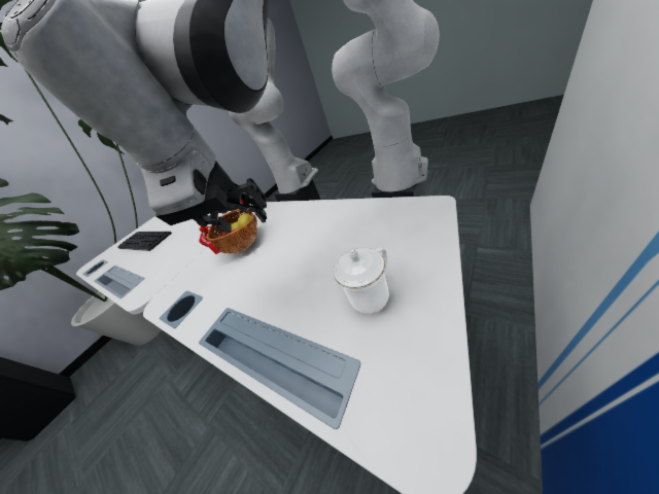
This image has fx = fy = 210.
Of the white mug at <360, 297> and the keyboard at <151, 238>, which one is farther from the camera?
the keyboard
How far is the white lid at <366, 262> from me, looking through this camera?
14.0 inches
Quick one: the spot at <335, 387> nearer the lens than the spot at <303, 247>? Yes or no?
yes
